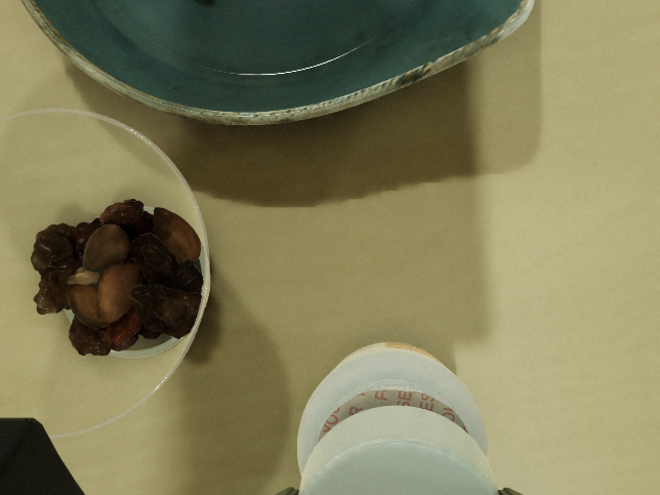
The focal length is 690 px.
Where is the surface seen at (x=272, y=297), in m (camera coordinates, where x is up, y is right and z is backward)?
(-0.018, -0.021, -0.249)

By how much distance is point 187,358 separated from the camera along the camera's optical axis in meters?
0.249

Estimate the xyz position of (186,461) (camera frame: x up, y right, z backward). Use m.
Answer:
(-0.076, -0.051, -0.246)

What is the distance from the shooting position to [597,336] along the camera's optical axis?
0.238 m

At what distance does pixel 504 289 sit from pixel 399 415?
10.9cm

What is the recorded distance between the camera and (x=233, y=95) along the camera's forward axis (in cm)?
23.7

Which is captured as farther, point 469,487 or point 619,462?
point 619,462

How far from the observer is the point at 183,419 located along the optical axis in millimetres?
247

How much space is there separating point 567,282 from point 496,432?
5.8cm

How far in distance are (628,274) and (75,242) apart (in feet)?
0.640

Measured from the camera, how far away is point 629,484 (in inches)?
9.16

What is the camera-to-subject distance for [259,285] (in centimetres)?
25.0

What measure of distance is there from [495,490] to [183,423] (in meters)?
0.139

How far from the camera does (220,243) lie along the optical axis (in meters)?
0.252

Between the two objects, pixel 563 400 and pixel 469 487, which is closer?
pixel 469 487

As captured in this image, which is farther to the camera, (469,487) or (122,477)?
(122,477)

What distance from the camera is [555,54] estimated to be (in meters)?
0.249
